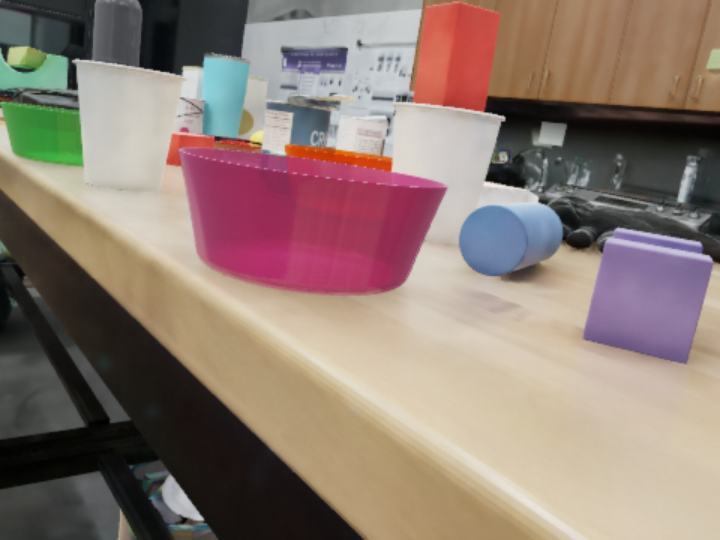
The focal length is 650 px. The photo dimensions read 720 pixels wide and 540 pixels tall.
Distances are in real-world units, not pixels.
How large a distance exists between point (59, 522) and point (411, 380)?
1754 millimetres

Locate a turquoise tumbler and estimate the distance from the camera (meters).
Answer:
(219, 74), 1.246 meters

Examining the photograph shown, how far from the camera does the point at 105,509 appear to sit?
171.4cm

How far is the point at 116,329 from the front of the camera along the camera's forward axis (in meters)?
0.405

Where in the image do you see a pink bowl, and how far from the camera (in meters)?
(326, 230), 0.242 meters

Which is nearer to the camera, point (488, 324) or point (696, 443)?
point (696, 443)

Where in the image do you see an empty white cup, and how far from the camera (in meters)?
[114, 137], 0.471 meters

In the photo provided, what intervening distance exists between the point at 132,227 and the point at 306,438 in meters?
0.204

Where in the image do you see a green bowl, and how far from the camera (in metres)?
[51, 144], 0.573 metres

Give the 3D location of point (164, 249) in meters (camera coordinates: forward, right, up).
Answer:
(0.305, -0.093, 0.010)

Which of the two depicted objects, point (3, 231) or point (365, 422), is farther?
point (3, 231)

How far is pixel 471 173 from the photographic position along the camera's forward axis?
436 millimetres

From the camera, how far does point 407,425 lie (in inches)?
6.23

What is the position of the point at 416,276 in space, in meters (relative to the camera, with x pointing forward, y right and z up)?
(0.325, 0.028, -0.003)

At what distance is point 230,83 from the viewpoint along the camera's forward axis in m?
1.254

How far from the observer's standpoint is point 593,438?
0.162 metres

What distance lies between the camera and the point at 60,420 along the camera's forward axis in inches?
83.58

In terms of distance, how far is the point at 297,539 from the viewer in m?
0.233

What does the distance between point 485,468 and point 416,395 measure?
0.120 ft

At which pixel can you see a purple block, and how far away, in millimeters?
(633,279), 243 millimeters

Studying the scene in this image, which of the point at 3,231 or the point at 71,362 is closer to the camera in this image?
the point at 3,231

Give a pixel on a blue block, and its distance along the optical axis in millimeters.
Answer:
(498, 245), 349 millimeters

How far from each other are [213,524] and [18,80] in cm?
120.0
